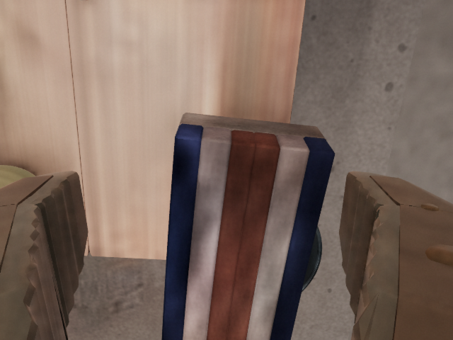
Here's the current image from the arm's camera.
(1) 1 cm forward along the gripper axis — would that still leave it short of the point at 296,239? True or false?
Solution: true
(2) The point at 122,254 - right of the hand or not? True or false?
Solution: false
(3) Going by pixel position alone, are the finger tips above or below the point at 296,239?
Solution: above
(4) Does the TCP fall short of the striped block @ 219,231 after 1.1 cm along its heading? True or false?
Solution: true
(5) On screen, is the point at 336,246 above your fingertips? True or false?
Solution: false
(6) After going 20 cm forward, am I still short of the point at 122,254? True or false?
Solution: false
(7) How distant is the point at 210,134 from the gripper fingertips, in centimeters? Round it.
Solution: 3 cm
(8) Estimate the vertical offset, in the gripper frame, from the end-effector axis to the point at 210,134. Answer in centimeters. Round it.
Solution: 1 cm up
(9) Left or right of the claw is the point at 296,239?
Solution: right
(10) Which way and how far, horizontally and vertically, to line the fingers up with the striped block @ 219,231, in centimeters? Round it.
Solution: 0 cm to the right and 3 cm down
